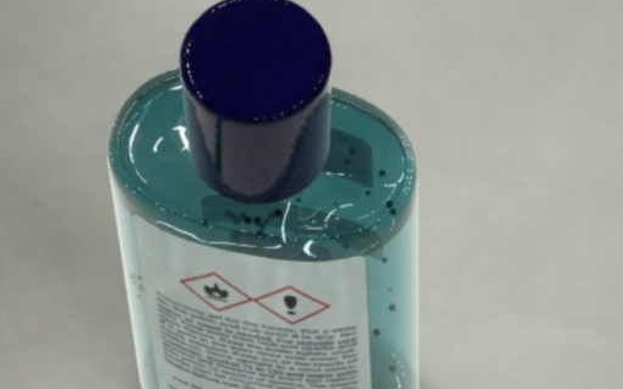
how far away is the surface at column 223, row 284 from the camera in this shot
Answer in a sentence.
The depth is 24.1 inches.
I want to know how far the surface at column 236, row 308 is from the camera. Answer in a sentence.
Its depth is about 24.3 inches.
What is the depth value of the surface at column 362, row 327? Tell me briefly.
Estimated at 24.5 inches.
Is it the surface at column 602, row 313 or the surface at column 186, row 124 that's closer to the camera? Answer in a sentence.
That's the surface at column 186, row 124.
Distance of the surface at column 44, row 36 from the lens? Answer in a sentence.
I'd estimate 28.1 inches.
